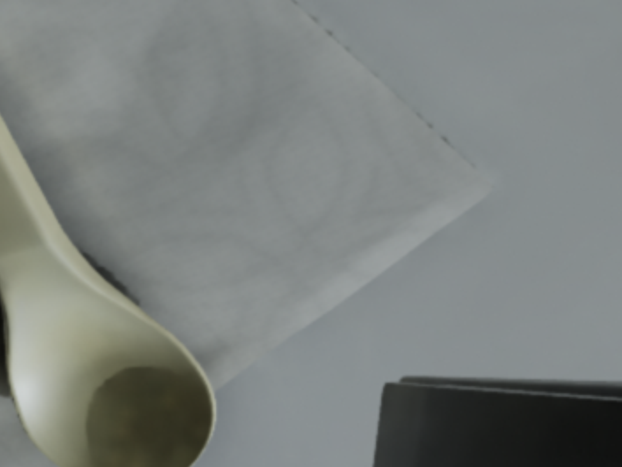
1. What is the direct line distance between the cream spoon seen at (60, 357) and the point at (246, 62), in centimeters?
Approx. 6.7 centimeters
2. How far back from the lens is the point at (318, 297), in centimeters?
Approx. 22.5 centimeters
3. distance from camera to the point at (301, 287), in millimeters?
Approx. 222 millimeters
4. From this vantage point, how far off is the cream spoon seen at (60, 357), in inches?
Approx. 8.8 inches
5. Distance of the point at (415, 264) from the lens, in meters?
Approx. 0.226 meters
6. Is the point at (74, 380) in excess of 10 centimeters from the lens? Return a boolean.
True
